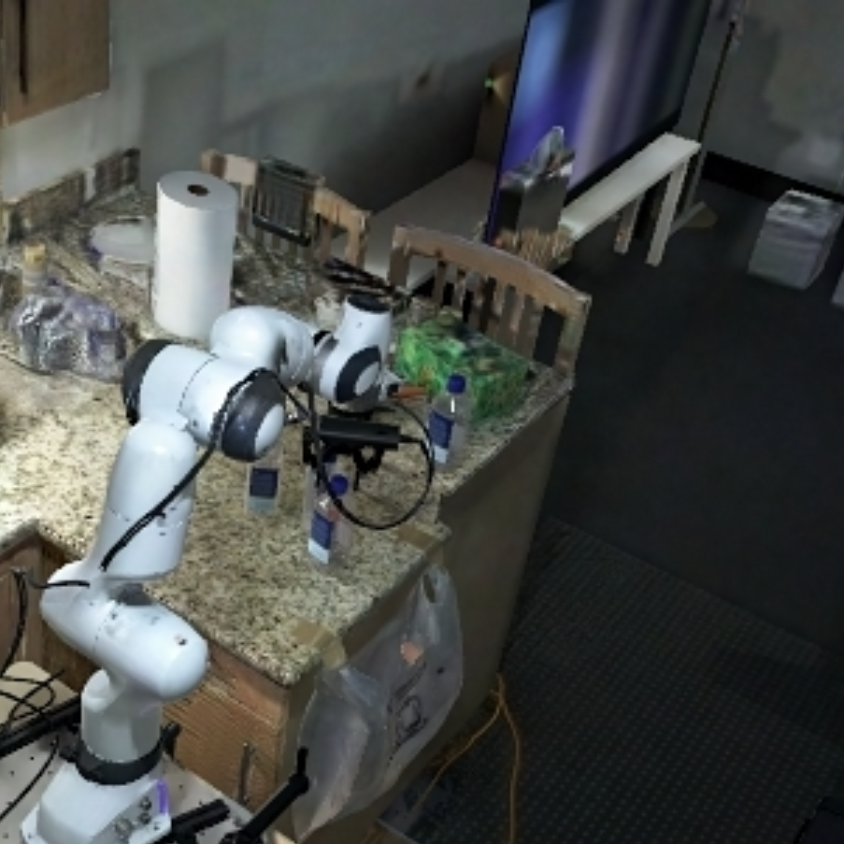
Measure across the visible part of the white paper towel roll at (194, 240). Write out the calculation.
Real size: about 32.5 cm
Opposite edges: (189, 336), (199, 171)
Apparent size = sqrt((199 - 189)^2 + (336 - 171)^2) = 165 px
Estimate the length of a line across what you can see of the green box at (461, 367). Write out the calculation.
Real size: about 24.7 cm
Opposite edges: (406, 330), (513, 403)
Apparent size = sqrt((513 - 406)^2 + (403 - 330)^2) = 130 px
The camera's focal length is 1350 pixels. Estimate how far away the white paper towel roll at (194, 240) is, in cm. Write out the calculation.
Depth = focal length * real size / apparent size = 1350 * 32.5 / 165 = 265.9 cm
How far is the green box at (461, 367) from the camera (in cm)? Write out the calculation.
Depth = focal length * real size / apparent size = 1350 * 24.7 / 130 = 256.5 cm
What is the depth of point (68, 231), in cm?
303.2
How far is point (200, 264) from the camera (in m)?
2.607
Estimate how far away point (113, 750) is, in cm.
182.3
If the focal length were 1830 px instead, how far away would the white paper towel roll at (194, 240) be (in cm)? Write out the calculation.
Depth = focal length * real size / apparent size = 1830 * 32.5 / 165 = 360.5 cm
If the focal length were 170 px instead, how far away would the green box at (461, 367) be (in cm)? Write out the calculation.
Depth = focal length * real size / apparent size = 170 * 24.7 / 130 = 32.3 cm
